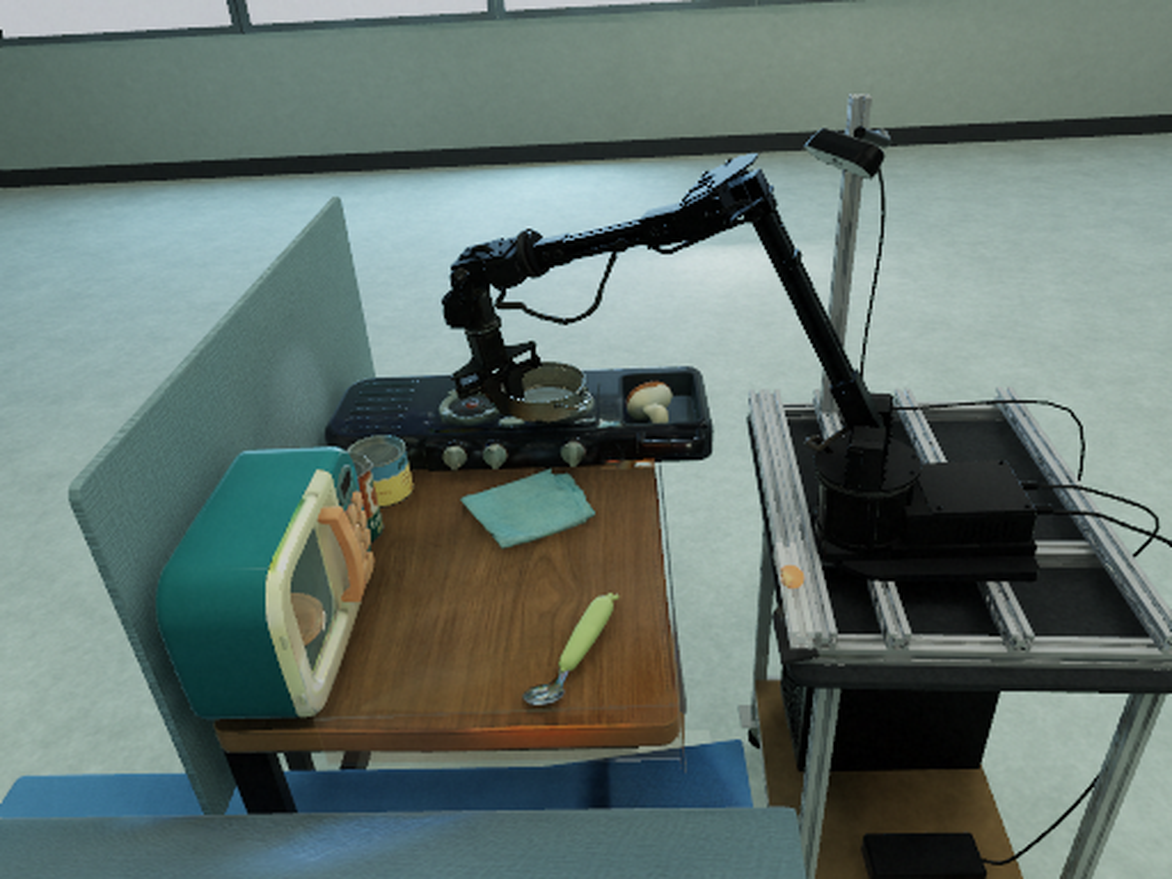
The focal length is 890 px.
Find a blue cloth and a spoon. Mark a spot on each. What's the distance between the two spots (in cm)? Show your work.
Blue cloth: pixel (561, 511), depth ≈ 96.7 cm
Spoon: pixel (568, 660), depth ≈ 77.2 cm
Gap in the image plane ≈ 11.4 cm
Depth gap = 96.7 − 77.2 = 19.5 cm
Distance = √(gap in the image plane² + depth gap²) = √(11.4² + 19.5²) = 22.6 cm
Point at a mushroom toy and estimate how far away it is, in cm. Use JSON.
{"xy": [646, 401], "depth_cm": 109.1}
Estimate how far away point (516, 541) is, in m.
0.929
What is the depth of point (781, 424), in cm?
111.8
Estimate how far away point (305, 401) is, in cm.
105.1
